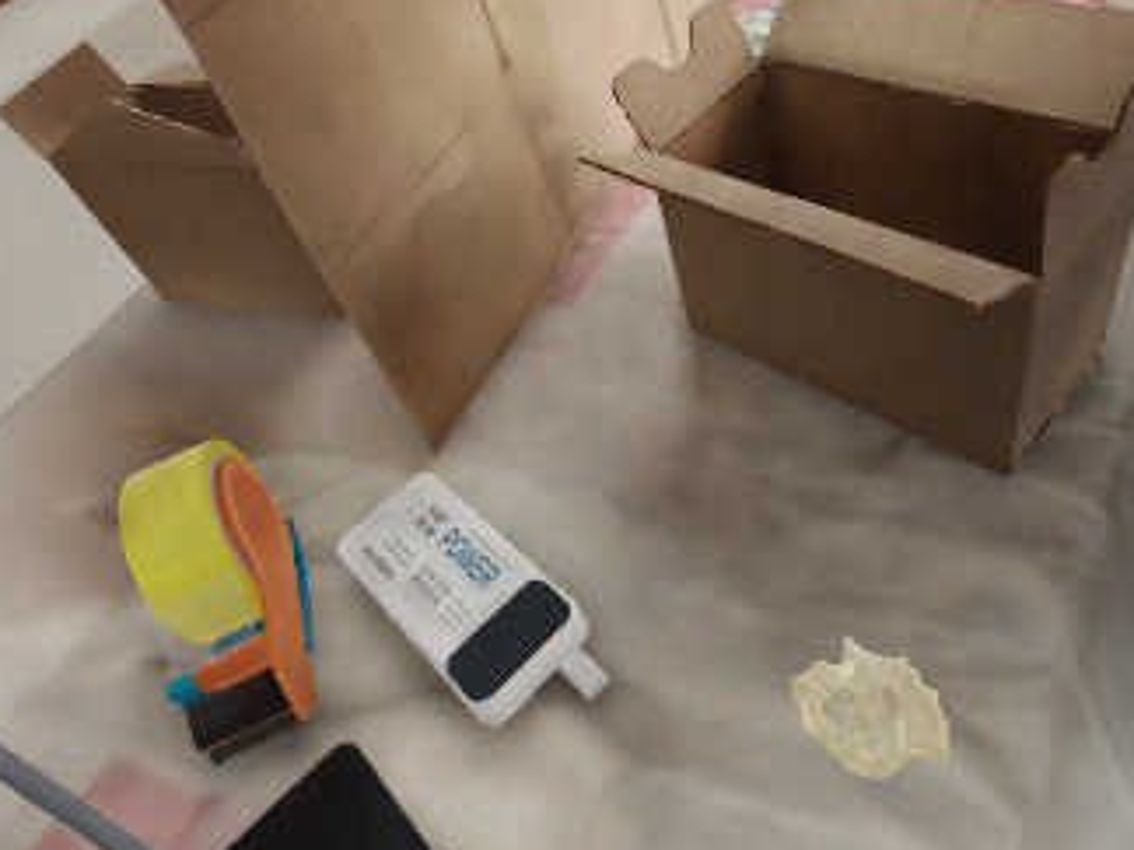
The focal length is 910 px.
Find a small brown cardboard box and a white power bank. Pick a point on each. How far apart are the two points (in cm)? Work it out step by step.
Small brown cardboard box: pixel (936, 306), depth ≈ 40.7 cm
White power bank: pixel (509, 620), depth ≈ 44.7 cm
Offset in the image plane ≈ 24.7 cm
Depth offset = 44.7 - 40.7 = 4.0 cm
Distance = sqrt(offset in the image plane^2 + depth offset^2) = sqrt(24.7^2 + 4.0^2) = 25.0 cm
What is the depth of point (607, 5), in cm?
68.2
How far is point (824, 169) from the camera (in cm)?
54.8
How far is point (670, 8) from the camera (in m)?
0.769
